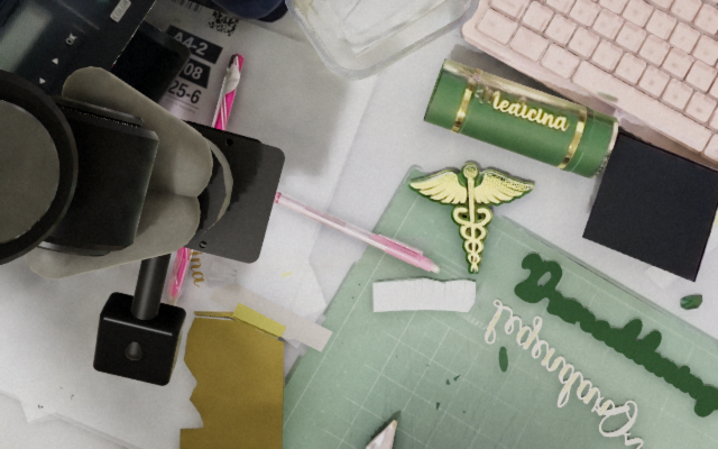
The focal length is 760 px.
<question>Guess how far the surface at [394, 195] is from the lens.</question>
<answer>Approximately 53.9 cm.</answer>
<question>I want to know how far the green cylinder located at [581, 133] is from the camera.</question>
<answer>I'd say 50.4 cm.</answer>
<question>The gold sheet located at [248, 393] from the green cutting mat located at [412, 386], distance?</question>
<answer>approx 11.0 cm</answer>
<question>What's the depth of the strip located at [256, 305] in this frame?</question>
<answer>Approximately 52.0 cm.</answer>
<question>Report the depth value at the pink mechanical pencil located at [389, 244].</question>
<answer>It's about 52.3 cm away.</answer>
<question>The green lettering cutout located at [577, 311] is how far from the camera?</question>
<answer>Close to 52.9 cm.</answer>
